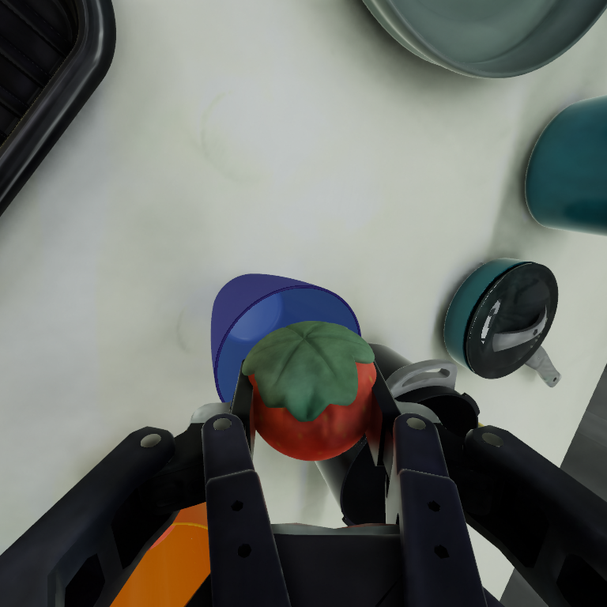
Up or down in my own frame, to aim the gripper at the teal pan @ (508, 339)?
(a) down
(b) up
a
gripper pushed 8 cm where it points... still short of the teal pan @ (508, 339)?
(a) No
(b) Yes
b
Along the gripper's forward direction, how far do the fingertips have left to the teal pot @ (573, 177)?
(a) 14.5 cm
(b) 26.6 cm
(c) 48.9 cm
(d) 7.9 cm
a
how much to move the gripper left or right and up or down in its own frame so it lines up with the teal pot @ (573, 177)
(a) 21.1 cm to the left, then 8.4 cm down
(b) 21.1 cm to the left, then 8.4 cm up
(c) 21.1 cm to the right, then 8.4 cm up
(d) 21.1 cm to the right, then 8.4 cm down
c
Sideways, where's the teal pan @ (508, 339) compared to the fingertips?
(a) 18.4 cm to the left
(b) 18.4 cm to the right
b
